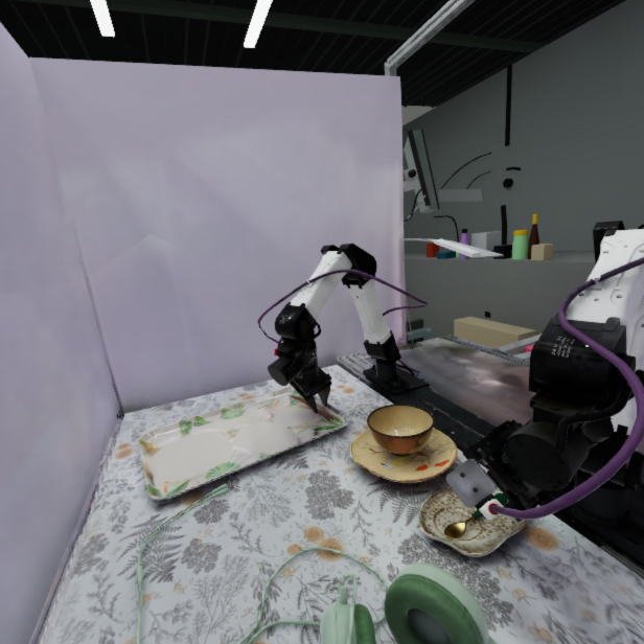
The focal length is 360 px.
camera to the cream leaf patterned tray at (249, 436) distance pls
33.2 in
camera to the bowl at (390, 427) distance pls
30.1 in
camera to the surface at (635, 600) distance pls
16.2 in
